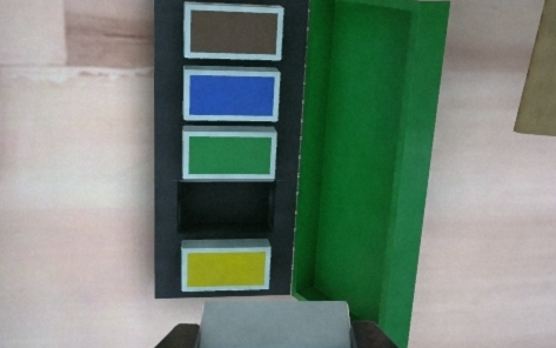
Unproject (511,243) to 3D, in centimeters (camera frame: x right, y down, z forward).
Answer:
(7.9, 2.4, 23.7)

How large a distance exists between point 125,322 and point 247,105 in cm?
8.4

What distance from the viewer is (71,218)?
0.691 ft

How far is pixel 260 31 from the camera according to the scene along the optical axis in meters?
0.186

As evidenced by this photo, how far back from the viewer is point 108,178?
0.209 m

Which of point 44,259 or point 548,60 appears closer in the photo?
point 548,60

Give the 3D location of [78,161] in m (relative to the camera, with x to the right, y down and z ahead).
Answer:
(-0.059, -0.004, 0.206)

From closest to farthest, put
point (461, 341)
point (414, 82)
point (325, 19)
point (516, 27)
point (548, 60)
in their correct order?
1. point (548, 60)
2. point (414, 82)
3. point (325, 19)
4. point (516, 27)
5. point (461, 341)

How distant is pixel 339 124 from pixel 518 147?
67mm

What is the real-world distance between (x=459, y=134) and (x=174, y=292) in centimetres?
10.1

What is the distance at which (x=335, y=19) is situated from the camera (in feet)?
0.638

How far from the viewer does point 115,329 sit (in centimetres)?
22.5

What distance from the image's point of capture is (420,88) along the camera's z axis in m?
0.166

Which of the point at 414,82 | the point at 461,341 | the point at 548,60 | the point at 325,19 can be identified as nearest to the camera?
the point at 548,60

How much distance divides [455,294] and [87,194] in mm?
127

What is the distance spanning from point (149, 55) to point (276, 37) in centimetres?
3.8

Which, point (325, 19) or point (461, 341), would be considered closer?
point (325, 19)

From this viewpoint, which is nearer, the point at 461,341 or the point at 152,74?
the point at 152,74

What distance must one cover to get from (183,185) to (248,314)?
0.092 meters

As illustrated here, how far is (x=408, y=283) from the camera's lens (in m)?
0.184

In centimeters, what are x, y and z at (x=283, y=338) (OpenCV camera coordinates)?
(0.1, 2.8, 11.8)

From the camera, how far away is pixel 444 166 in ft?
0.736

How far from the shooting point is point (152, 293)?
0.223 metres
